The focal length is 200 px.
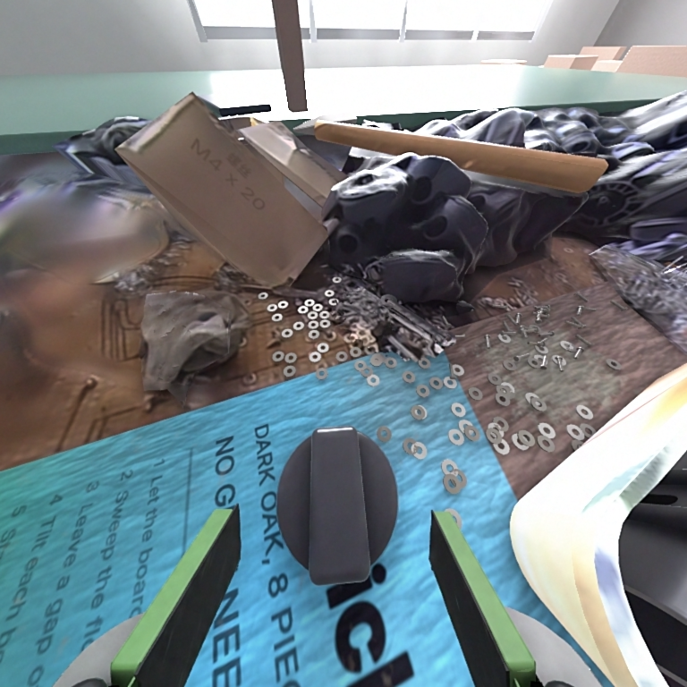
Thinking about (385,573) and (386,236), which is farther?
(386,236)

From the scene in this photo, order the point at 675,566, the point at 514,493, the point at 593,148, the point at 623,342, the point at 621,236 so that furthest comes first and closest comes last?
1. the point at 593,148
2. the point at 621,236
3. the point at 623,342
4. the point at 514,493
5. the point at 675,566

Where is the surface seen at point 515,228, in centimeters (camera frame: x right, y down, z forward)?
(19.0, -12.7, 22.3)

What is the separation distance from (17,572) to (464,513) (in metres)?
0.221

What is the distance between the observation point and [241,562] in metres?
0.098

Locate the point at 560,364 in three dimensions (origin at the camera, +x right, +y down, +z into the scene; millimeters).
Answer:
(166, 16, 155)

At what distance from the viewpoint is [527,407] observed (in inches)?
5.49

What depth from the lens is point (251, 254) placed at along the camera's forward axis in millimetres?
202

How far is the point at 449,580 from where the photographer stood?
6.2 cm

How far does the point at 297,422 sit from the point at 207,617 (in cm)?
8.0

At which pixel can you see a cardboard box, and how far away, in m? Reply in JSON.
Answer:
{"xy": [262, 216], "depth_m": 0.207}

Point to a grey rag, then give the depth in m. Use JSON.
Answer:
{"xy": [191, 324], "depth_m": 0.152}

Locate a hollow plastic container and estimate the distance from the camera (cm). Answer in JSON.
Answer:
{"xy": [608, 483], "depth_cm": 6.4}

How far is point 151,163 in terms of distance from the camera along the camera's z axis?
18.2cm

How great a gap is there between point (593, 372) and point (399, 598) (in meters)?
0.200

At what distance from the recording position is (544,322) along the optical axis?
18.2cm

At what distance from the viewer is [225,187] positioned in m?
0.197

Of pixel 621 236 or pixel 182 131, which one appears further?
pixel 621 236

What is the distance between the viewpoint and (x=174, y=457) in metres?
0.123

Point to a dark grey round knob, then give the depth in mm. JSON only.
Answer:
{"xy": [325, 493], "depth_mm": 89}

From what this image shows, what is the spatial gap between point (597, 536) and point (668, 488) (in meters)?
0.066
